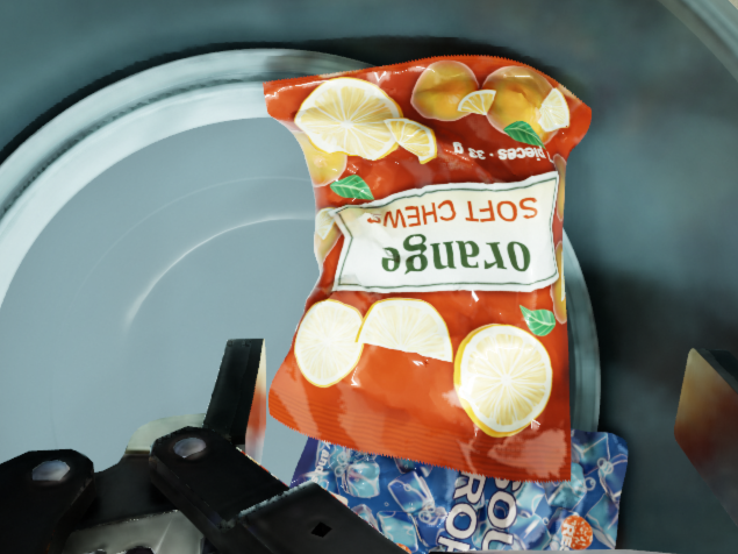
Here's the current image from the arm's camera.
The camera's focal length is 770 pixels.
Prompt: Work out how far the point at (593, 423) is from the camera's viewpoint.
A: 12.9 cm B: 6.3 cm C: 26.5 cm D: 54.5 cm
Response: C

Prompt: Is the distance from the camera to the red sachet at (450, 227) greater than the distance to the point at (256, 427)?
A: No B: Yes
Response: B

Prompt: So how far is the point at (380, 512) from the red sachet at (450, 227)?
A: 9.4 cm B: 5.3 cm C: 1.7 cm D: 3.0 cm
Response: A

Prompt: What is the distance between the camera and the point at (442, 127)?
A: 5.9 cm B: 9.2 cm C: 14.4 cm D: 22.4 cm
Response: D

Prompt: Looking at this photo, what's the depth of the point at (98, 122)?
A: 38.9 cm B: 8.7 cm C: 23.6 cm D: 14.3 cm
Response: C

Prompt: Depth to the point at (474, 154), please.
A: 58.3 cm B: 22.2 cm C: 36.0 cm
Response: B

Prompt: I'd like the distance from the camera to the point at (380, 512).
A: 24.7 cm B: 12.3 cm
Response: A

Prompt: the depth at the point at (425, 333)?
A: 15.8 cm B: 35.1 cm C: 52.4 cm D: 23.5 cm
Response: D

